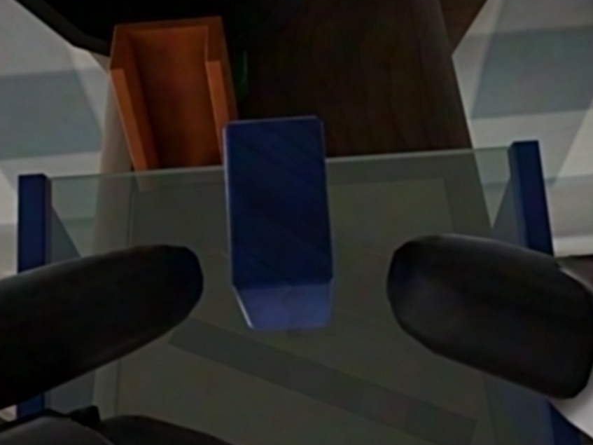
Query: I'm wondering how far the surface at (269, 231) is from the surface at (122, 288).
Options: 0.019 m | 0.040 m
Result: 0.019 m
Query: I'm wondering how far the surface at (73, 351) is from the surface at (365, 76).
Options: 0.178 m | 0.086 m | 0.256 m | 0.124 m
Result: 0.124 m
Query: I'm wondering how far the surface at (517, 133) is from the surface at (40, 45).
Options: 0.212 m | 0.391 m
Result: 0.212 m
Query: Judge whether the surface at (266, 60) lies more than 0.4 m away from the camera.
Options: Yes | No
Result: No
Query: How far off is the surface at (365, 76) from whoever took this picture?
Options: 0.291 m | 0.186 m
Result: 0.186 m
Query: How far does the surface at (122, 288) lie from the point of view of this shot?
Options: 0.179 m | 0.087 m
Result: 0.087 m
